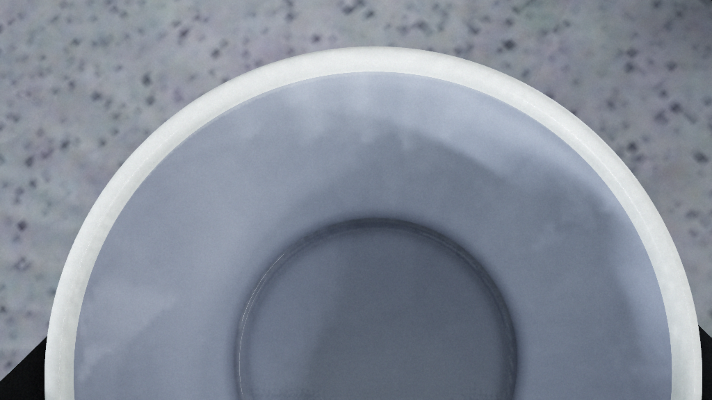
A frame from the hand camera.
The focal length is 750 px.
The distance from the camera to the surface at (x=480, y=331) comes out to 183 millimeters.
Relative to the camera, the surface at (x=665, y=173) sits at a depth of 192 millimeters.
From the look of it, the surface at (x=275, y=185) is 144 millimeters from the camera.
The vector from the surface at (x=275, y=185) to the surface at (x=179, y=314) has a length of 31 millimeters.
